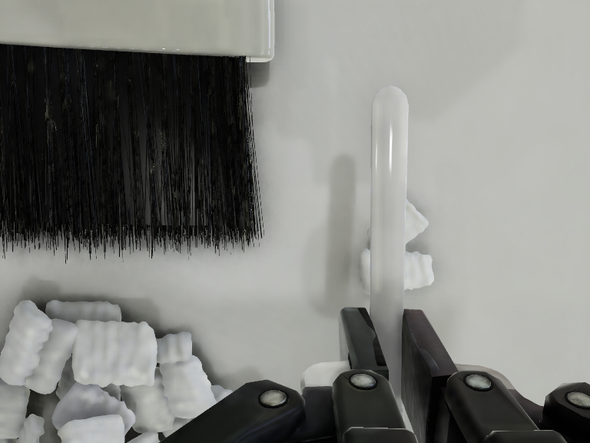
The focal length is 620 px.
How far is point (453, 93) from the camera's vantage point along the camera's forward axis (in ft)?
0.76

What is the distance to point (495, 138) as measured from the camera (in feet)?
0.77

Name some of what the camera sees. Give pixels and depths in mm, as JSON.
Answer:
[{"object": "small white utensil", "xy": [382, 290], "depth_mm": 162}]

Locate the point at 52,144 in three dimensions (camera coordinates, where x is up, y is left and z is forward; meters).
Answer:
(0.024, 0.076, 0.194)

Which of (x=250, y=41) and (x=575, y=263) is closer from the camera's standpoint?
(x=250, y=41)

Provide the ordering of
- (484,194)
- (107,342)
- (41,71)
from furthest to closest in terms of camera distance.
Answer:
1. (484,194)
2. (107,342)
3. (41,71)

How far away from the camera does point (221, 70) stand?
0.639ft

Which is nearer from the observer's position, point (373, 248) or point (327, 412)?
point (327, 412)

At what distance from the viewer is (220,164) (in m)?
0.20

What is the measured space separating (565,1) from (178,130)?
151 mm

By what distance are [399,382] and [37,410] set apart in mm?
147

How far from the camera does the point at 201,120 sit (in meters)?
0.20

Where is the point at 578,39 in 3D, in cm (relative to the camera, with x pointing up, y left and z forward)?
(6.8, -10.7, 23.2)

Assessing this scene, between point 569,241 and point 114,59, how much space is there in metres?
0.18

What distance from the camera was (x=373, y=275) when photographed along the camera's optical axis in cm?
16.2

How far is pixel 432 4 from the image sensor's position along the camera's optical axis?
0.22 meters

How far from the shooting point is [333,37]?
0.727 ft

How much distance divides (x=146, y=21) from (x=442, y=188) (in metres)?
0.12
